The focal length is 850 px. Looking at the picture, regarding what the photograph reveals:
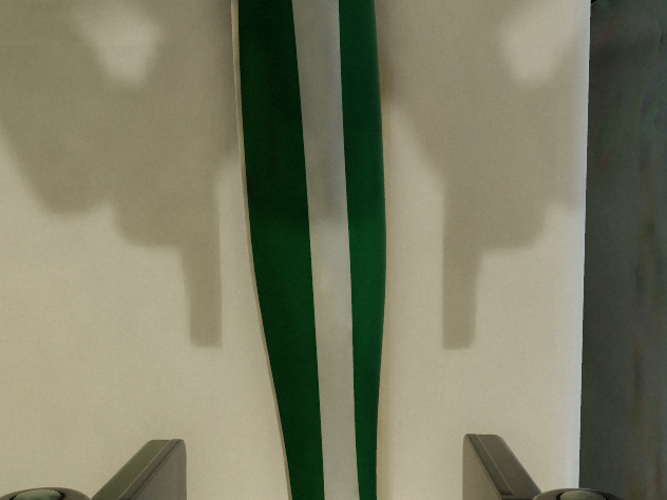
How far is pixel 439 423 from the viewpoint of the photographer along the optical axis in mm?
179

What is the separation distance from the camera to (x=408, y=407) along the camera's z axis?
0.18 metres

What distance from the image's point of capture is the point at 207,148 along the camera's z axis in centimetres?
17.7

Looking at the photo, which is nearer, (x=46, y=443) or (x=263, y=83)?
(x=263, y=83)

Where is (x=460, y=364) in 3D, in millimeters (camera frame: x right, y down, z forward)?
(27, 24, 178)

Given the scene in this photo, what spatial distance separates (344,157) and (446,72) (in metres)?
0.04

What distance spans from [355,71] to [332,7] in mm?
12

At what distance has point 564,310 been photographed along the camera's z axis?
0.18 metres

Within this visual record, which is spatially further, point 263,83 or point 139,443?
point 139,443

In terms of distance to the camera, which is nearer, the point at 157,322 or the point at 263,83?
the point at 263,83

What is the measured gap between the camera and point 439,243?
0.578 ft

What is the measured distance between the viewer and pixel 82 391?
0.18 metres

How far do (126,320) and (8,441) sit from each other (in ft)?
0.12

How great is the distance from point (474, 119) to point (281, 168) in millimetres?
51

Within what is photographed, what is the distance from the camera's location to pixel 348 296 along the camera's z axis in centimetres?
13.8

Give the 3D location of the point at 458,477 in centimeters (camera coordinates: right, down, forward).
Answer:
(2.7, 4.8, 18.0)

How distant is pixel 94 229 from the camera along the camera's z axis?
17.9 cm
